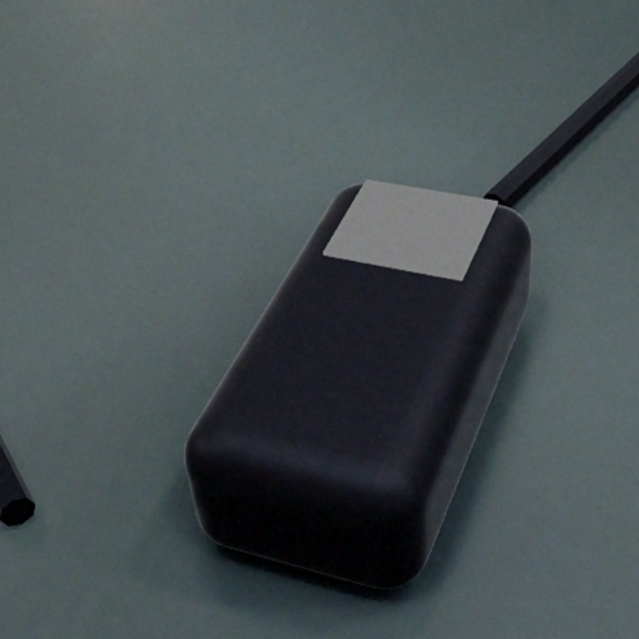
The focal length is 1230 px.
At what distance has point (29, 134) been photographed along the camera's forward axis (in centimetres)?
33.7

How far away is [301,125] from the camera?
0.330m

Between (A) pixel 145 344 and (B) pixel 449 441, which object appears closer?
(B) pixel 449 441

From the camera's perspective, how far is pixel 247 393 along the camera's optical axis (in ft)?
0.700

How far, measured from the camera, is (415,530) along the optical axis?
20.2 cm

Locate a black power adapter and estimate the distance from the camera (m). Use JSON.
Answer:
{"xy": [402, 406], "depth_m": 0.208}

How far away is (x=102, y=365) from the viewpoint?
266mm

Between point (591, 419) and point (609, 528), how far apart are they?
0.090ft

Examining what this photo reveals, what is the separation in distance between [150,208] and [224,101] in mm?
50

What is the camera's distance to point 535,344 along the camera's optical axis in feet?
0.854

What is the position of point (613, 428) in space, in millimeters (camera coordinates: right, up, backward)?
(58, -21, -241)

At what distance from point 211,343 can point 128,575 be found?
0.204ft

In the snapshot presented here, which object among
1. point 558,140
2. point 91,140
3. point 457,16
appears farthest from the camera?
point 457,16

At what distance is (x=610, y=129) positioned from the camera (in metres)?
0.317

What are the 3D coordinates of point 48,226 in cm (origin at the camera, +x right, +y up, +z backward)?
(-6.7, 2.3, -30.5)

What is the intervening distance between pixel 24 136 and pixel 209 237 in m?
0.074

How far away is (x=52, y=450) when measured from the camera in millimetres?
249
